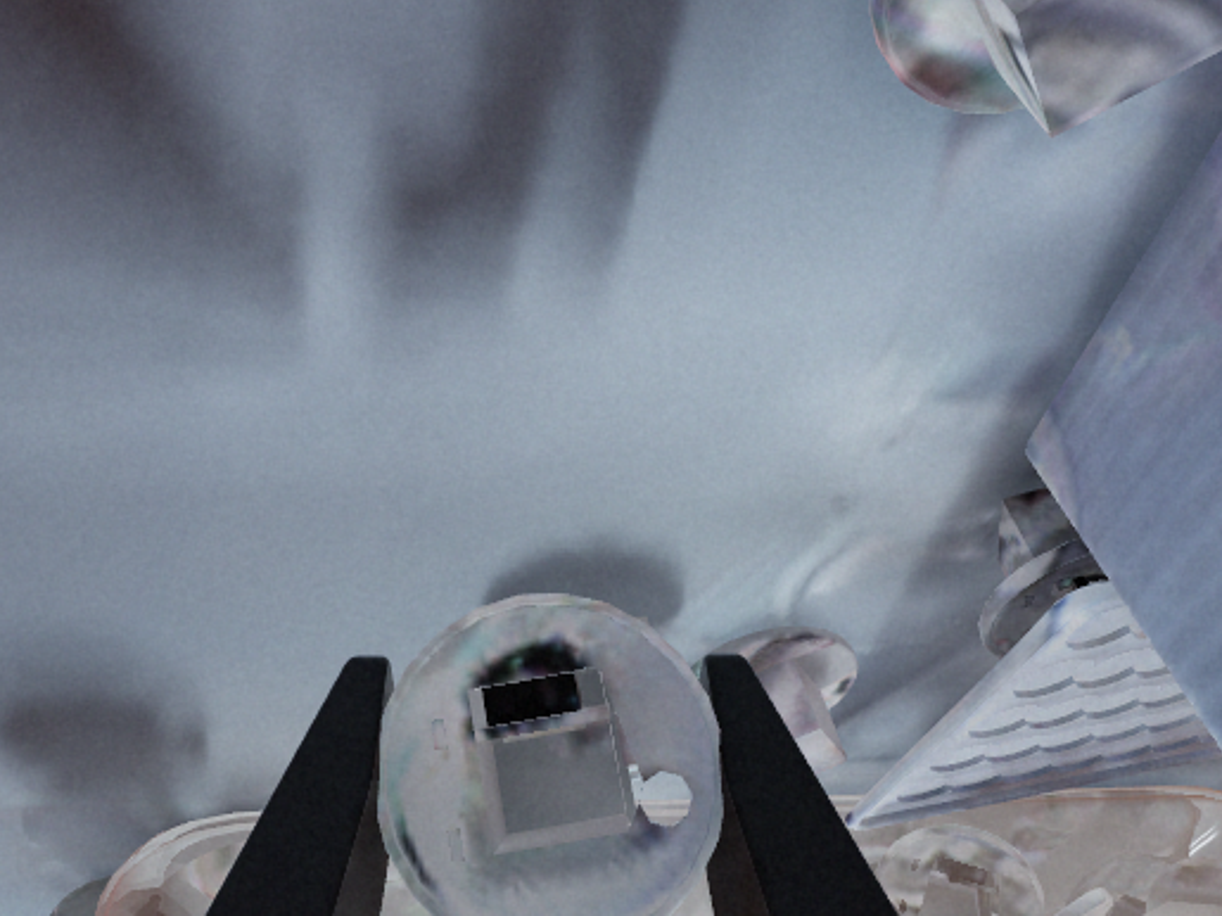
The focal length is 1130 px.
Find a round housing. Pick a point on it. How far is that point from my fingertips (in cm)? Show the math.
Where the fingertips would meet: pixel (525, 680), depth ≈ 11.8 cm
Round housing: pixel (568, 677), depth ≈ 10.8 cm
Ahead = object depth − fingertip depth = 10.8 − 11.8 = -1.0 cm
Right of the fingertips ≈ 0.4 cm
Down from the fingertips ≈ -0.3 cm
Total distance = √(ahead² + right² + down²) = √((-1.0)² + 0.4² + (-0.3)²) = 1.1 cm
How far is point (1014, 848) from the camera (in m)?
0.226
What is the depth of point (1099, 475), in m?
0.147
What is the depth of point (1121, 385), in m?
0.142
